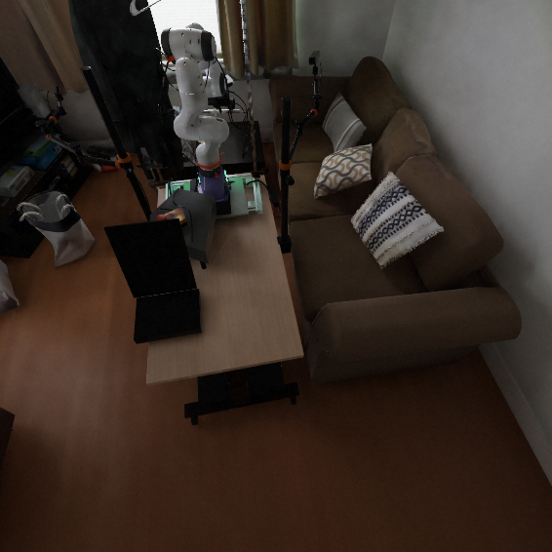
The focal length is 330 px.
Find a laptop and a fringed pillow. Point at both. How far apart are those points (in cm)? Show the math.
Laptop: at (158, 259), depth ≈ 133.6 cm
Fringed pillow: at (392, 205), depth ≈ 184.3 cm
Difference across the image ≈ 114.0 cm
Depth difference = 184.3 - 133.6 = 50.7 cm
Distance = √(difference across the image² + depth difference²) = √(114.0² + 50.7²) = 124.8 cm
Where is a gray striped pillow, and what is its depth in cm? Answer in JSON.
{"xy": [340, 130], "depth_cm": 250.5}
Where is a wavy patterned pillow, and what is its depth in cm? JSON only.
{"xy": [349, 163], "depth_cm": 214.4}
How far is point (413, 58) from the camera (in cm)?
250.8
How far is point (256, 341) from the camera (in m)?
1.38
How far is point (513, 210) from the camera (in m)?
1.79
